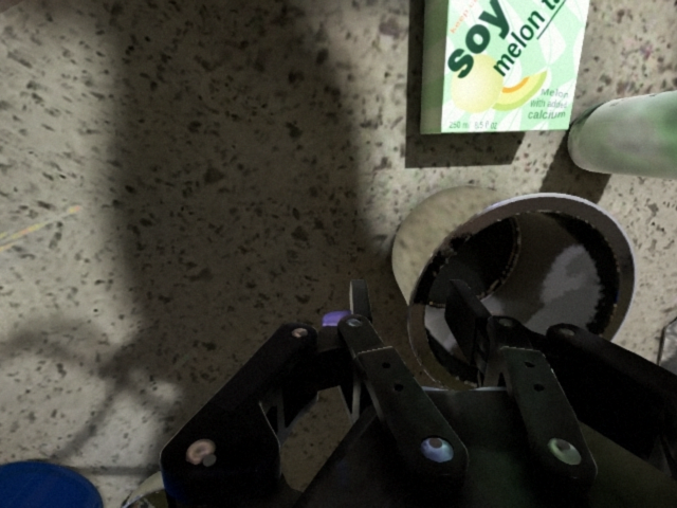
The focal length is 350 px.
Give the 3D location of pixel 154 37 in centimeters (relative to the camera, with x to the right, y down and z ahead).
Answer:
(-9.3, -11.0, 18.1)

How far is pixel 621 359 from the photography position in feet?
0.33

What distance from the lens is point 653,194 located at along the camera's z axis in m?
0.22

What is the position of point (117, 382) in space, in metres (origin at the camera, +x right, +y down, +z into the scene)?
(-0.150, 0.088, 0.243)

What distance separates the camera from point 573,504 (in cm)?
6.4

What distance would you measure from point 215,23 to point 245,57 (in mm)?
21

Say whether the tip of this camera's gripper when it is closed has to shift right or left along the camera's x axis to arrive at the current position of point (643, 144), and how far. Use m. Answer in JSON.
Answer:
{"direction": "right", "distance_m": 0.109}

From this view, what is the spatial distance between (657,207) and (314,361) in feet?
0.84

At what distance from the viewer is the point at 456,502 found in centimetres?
6.5

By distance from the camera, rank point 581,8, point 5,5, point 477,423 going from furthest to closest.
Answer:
point 5,5 > point 581,8 > point 477,423

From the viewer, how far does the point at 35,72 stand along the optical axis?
0.600 ft

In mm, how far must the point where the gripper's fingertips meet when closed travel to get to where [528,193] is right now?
118

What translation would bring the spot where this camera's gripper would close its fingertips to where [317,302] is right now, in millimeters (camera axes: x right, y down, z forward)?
(-46, 11, 65)

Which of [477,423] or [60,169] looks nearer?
[477,423]

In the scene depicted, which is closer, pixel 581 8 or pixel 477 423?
pixel 477 423

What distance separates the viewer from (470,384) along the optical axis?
0.16 meters

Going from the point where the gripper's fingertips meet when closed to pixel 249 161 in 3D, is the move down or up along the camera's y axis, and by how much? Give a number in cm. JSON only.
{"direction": "up", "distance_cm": 7.4}

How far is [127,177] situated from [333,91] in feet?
0.41

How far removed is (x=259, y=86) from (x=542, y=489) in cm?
20.2

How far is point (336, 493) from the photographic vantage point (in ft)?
0.22

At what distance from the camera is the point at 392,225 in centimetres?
22.0

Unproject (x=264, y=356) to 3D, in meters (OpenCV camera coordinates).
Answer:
(-0.022, 0.030, 0.104)

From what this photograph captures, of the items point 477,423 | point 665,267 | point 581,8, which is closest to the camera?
point 477,423

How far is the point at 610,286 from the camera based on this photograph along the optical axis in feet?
0.50

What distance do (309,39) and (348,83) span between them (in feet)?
0.10

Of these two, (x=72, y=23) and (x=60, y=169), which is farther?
(x=60, y=169)

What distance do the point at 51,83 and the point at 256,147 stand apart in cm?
10.6
